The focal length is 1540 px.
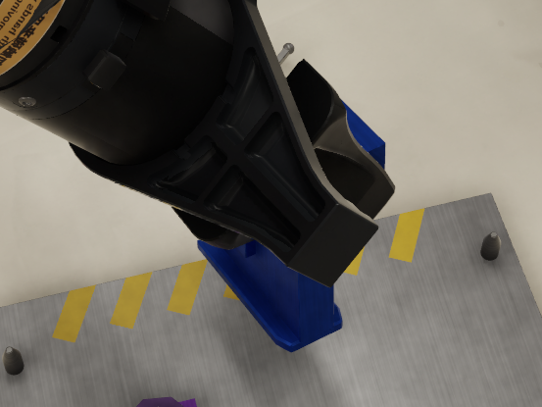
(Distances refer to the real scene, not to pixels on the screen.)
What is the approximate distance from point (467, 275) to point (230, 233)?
198mm

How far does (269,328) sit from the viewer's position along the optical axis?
53.1 cm

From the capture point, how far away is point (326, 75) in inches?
25.85

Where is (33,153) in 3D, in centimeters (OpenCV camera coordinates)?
(-9.8, -2.1, 63.5)

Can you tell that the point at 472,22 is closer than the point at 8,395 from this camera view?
No

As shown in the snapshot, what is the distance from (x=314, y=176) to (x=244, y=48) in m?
0.05

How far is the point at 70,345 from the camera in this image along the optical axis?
575mm

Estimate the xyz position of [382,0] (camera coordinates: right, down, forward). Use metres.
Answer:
(0.049, -0.089, 0.678)

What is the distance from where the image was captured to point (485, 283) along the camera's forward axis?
59.0 cm

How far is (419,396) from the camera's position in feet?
1.85

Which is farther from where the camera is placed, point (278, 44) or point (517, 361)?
point (278, 44)

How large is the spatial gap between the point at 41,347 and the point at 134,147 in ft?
0.63

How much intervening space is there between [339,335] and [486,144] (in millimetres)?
115

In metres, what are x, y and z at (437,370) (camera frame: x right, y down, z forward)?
(0.062, 0.062, 0.571)

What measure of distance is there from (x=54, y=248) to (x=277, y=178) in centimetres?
24.3

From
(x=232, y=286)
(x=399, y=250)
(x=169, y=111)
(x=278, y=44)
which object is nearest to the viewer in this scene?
(x=169, y=111)

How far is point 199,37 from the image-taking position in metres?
0.39

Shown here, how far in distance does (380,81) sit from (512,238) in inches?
3.61

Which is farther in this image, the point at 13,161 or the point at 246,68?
the point at 13,161

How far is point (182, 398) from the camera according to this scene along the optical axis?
1.851 feet

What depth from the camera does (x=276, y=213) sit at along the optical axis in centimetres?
38.4

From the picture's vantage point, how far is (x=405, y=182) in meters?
0.63

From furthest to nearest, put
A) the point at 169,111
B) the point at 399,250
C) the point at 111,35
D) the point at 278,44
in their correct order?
the point at 278,44 > the point at 399,250 > the point at 169,111 > the point at 111,35
